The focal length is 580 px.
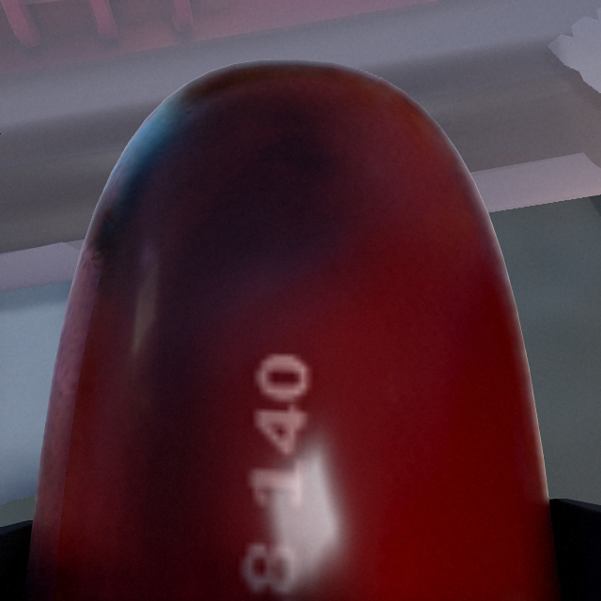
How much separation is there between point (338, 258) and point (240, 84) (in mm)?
32

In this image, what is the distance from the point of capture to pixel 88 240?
8.1 cm

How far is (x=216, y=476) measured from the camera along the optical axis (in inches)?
2.53

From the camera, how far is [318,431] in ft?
0.22

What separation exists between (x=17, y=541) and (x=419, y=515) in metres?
0.05

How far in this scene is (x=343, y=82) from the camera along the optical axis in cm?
8.6

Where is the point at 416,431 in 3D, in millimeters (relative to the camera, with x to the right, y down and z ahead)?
(13, 15, 67)

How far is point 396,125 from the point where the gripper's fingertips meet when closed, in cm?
6.2

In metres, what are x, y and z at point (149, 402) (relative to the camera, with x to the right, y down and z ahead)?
(-0.017, 0.012, 0.067)

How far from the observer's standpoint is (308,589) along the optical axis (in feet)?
0.20

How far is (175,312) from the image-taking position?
70 mm

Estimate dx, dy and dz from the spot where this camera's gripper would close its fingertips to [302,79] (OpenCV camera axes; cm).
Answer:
(0.1, -6.8, 0.3)

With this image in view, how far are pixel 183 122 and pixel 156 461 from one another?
0.05m

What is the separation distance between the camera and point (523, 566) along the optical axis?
68 millimetres

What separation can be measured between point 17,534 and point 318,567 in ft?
0.12

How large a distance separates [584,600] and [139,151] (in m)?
0.08

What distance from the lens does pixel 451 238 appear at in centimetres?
7.8

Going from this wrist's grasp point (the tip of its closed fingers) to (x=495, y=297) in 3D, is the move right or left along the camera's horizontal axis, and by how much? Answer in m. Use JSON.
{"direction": "right", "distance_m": 0.027}

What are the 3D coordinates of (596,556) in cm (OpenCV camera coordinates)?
(3.4, 2.9, 6.7)

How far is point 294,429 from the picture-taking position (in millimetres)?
66

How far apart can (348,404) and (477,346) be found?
1.9 centimetres
